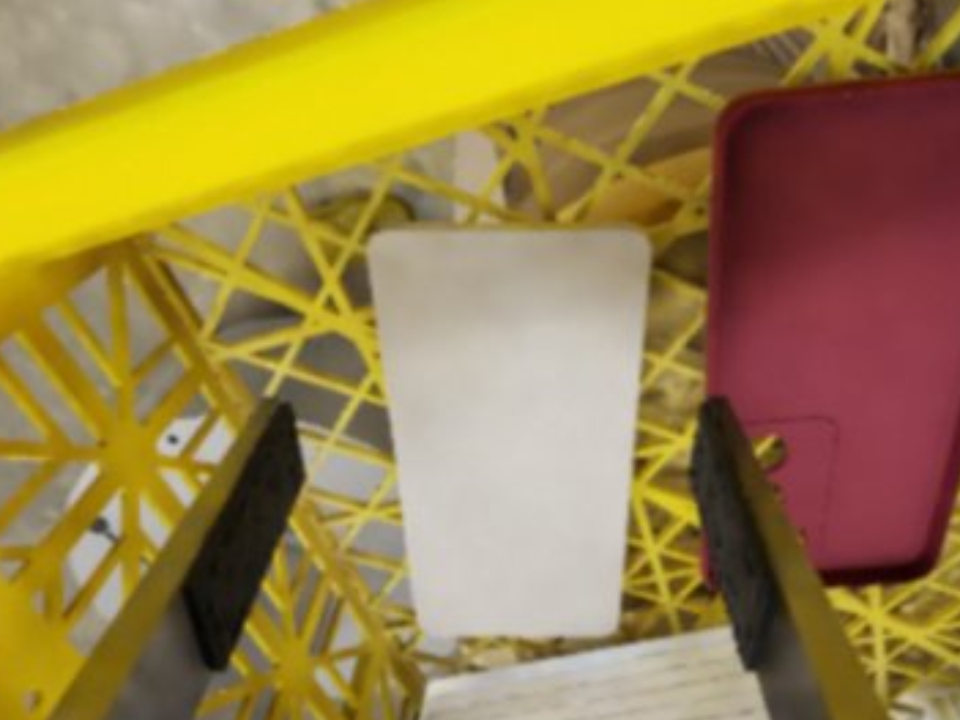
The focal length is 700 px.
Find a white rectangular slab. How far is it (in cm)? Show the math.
Position in the image: (521, 464)
Edge pixels: (391, 429), (634, 429)
Size in pixels = 634 − 391 = 243 px
Actual size ≈ 7.2 cm
Distance = focal length × actual size / size in pixels = 700 × 7.2 / 243 = 20.7 cm
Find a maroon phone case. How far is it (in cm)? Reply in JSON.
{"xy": [808, 239], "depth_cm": 18.1}
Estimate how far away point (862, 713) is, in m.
0.091
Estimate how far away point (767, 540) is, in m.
0.117
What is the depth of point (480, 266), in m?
0.180
